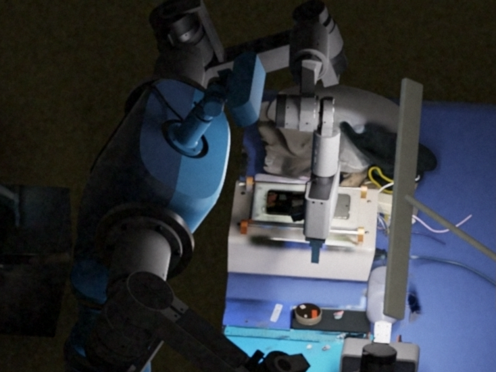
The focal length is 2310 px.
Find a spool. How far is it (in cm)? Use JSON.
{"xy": [303, 310], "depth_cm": 430.0}
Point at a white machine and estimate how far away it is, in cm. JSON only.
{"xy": [255, 230], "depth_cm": 435.8}
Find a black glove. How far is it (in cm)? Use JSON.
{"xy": [384, 154], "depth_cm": 456.1}
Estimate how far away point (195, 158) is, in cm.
395.6
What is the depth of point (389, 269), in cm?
386.4
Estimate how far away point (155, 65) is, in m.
4.227
